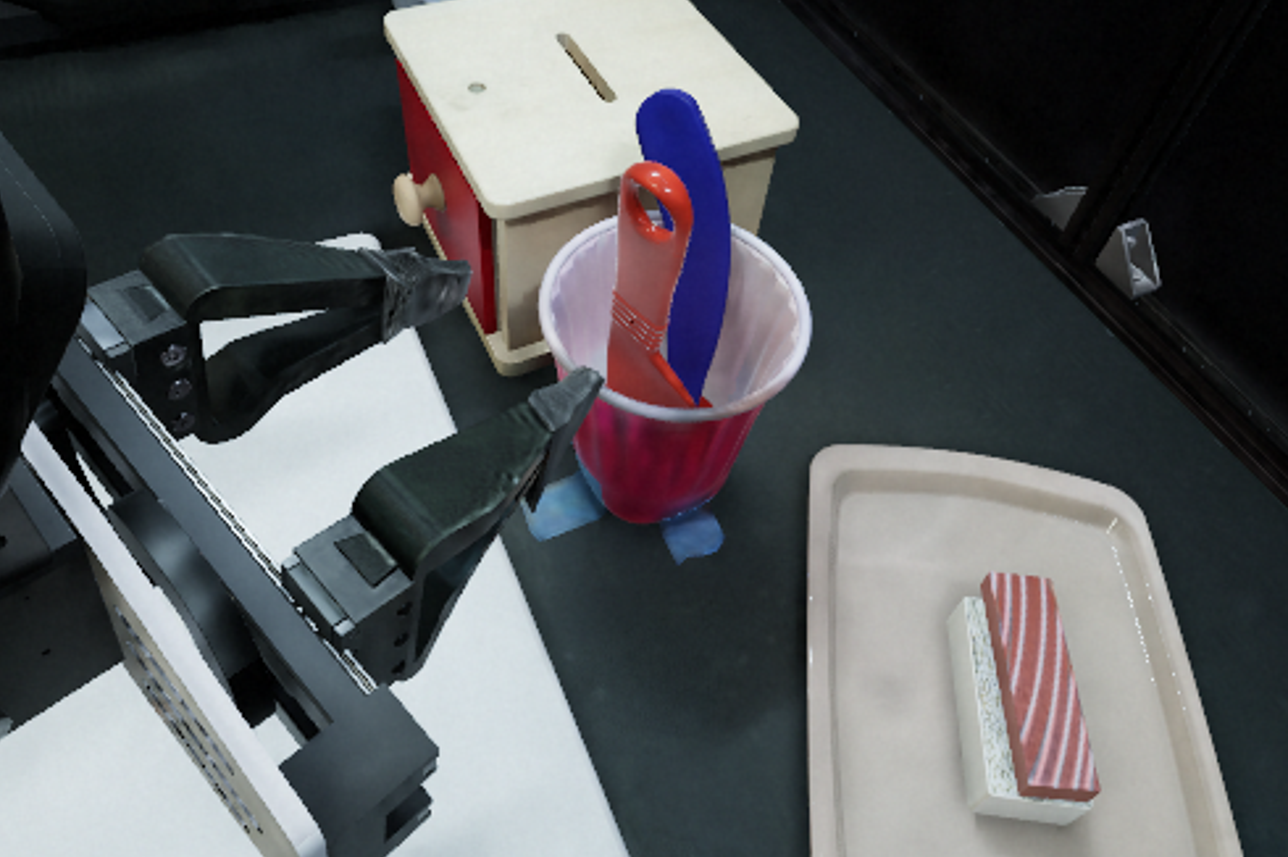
physical length of the red salmon slice: 0.08 meters
the red salmon slice width, estimated: 0.03 meters
the red salmon slice range from camera: 0.34 meters
